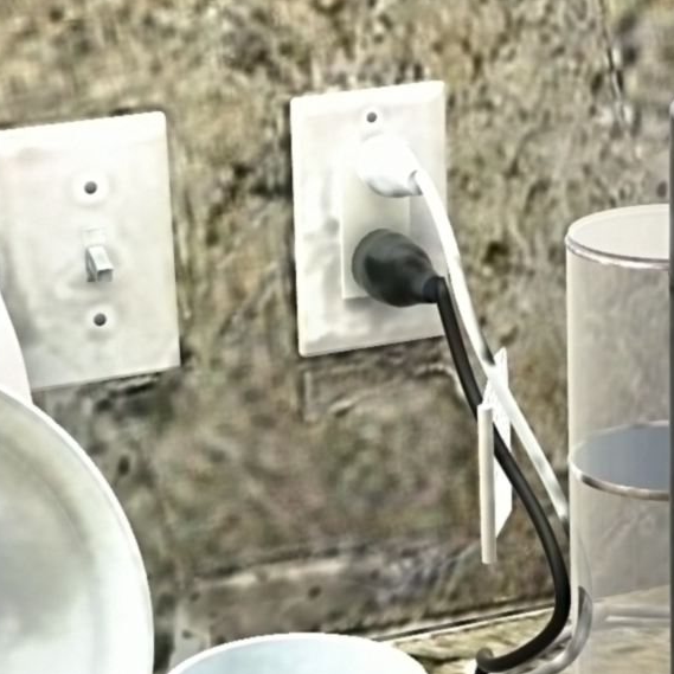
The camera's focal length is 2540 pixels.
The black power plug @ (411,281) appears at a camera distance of 1.08 m.
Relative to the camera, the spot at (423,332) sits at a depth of 1.15 m.
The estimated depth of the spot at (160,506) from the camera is 1.13 m.
